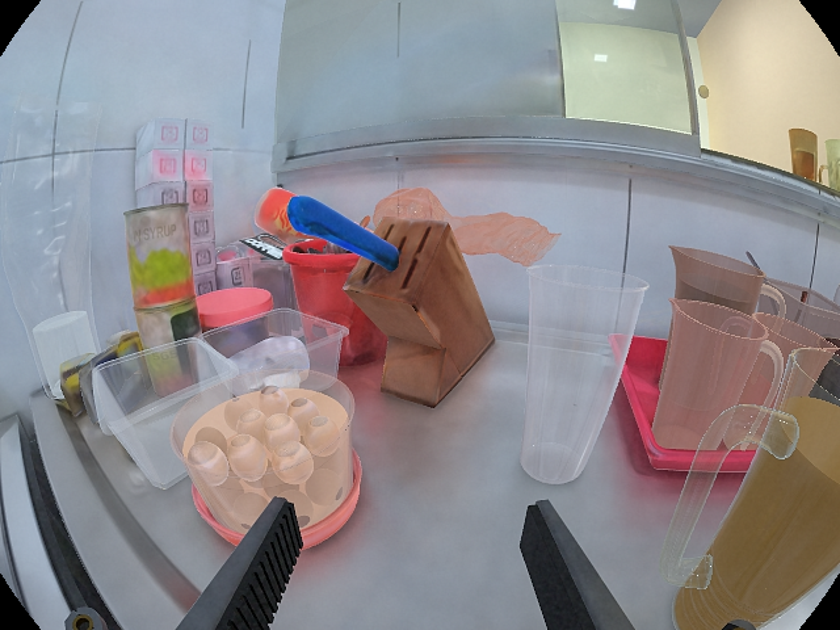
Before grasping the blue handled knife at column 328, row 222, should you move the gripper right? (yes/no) No.
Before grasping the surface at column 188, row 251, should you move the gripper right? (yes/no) No.
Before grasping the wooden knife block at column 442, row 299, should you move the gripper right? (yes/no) Yes.
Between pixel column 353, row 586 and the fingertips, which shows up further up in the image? The fingertips.
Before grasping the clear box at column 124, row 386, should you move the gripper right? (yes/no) No.
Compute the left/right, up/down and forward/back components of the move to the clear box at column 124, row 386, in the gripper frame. 30.8 cm to the left; 2.6 cm down; 14.7 cm forward.
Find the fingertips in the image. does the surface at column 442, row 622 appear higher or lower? Lower.
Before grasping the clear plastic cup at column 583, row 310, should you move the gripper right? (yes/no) Yes.
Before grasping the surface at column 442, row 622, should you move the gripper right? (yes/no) Yes.
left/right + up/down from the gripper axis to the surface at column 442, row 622 1.6 cm to the right; 10.0 cm down.
